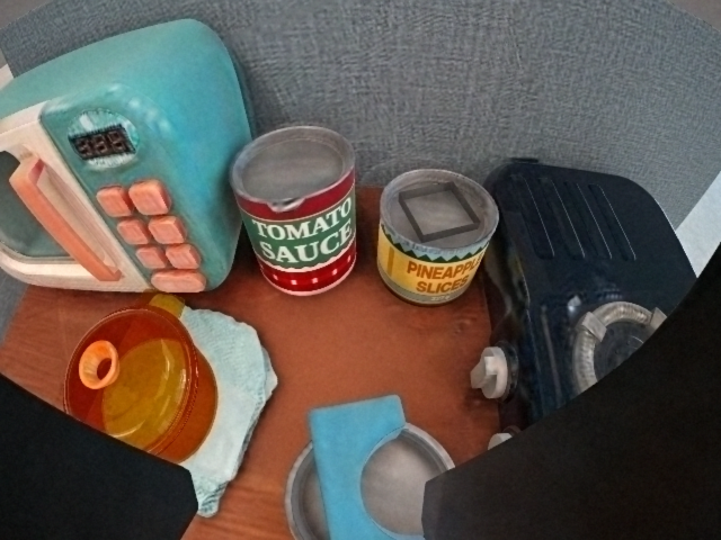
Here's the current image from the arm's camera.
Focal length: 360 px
The fingertips would draw even with the tomato sauce can at pixel x=303, y=264 after a forward move of 14.2 cm.
Only counting the approach direction, the pineapple can at pixel x=423, y=280 is forward of the fingertip plane by 14.1 cm.
In the plane at right angles to the fingers, the tool must move to align with the pineapple can at pixel x=423, y=280 by 4.7 cm to the right and 3.3 cm up.
The approach depth from the fingertips to pixel x=249, y=438 is about 10.9 cm.
The tool-frame vertical offset from the gripper line to the tomato sauce can at pixel x=303, y=264 comes out to 4.2 cm up.
Along where the gripper points, the separation between its tips and the stove knob at pixel x=491, y=370 is 10.6 cm.
The left/right displacement of the blue arch block at pixel x=371, y=422 relative to the tool tip is 1.5 cm to the right.
Relative to the gripper, pixel x=249, y=438 is on the left.
